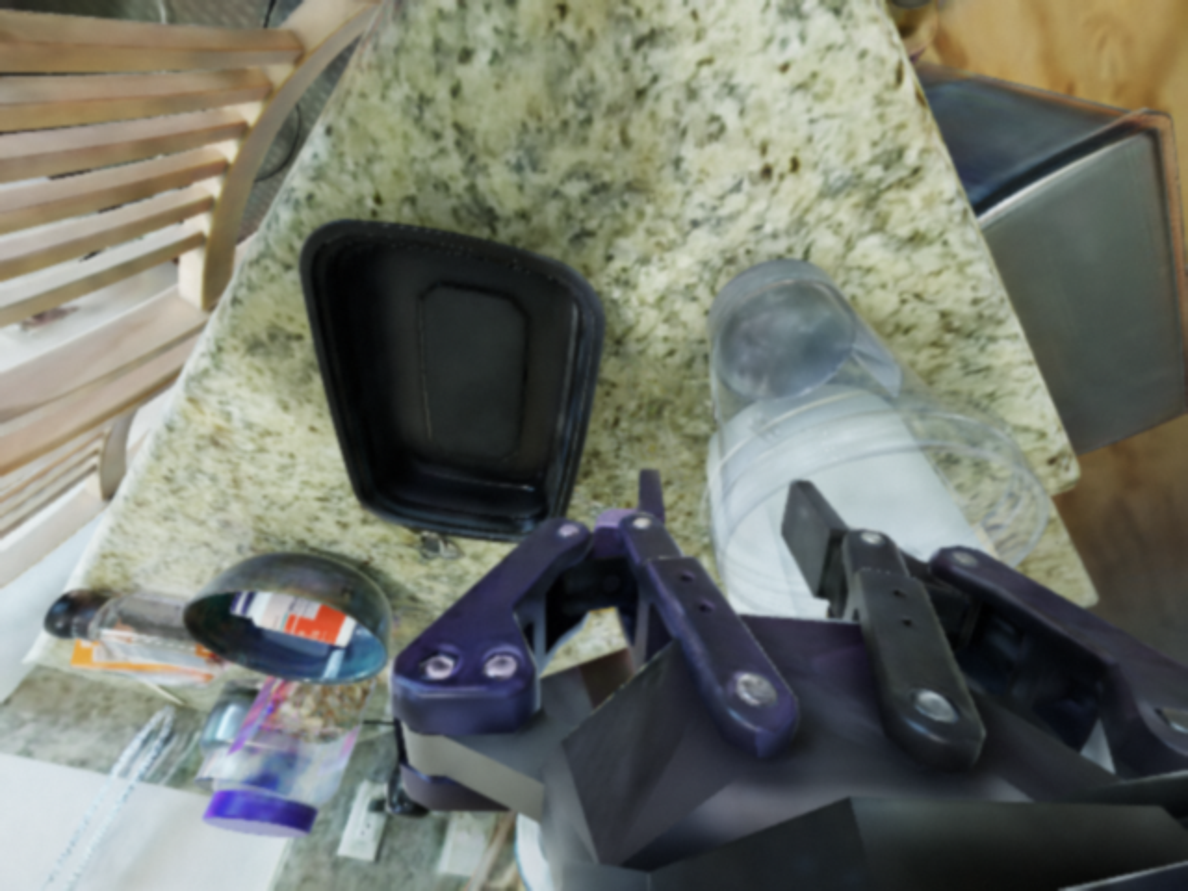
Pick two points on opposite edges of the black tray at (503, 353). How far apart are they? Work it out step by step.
Physical size ≈ 15.2 cm
Opposite edges: (317, 361), (592, 407)
Size in the image = √((592 - 317)² + (407 - 361)²) = 279 px
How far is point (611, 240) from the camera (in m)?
0.255
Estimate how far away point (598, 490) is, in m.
0.389
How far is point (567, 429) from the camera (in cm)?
30.7
